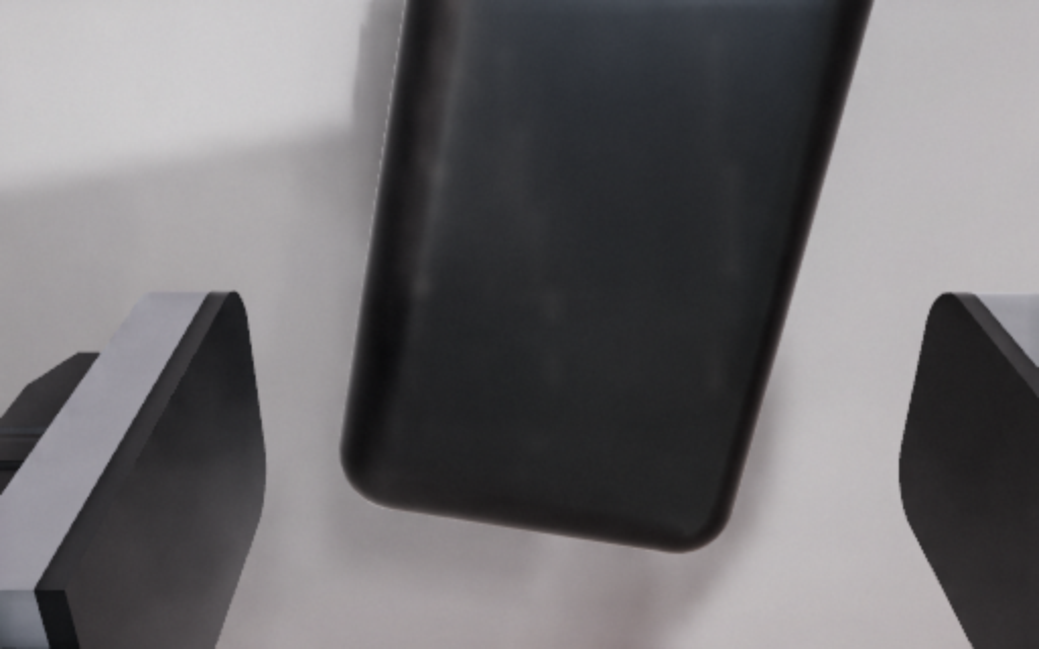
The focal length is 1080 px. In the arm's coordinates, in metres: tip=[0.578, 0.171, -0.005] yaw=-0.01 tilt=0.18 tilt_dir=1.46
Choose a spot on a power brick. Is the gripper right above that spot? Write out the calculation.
Power brick: pixel (581, 201)
Where the gripper would land: (579, 373)
Offset right in the picture ≈ 0.000 m
Offset up in the picture ≈ 0.016 m
Picture right, in the arm's axes = (cos(yaw), sin(yaw)) = (cos(-0.01), sin(-0.01)) = (1.000, -0.010)
Picture up, in the arm's axes = (-sin(yaw), cos(yaw)) = (0.010, 1.000)
Move = offset right · picture right + offset up · picture up = 0.000 · (1.000, -0.010) + 0.016 · (0.010, 1.000) = (0.000, 0.016) m
New position = tip + move = (0.578, 0.171) + (0.000, 0.016) = (0.578, 0.187) m
Length of the move = √(0.000² + 0.016²) = 0.016 m
Lined up (within 0.02 m)? 0.016 < 0.02, so yes
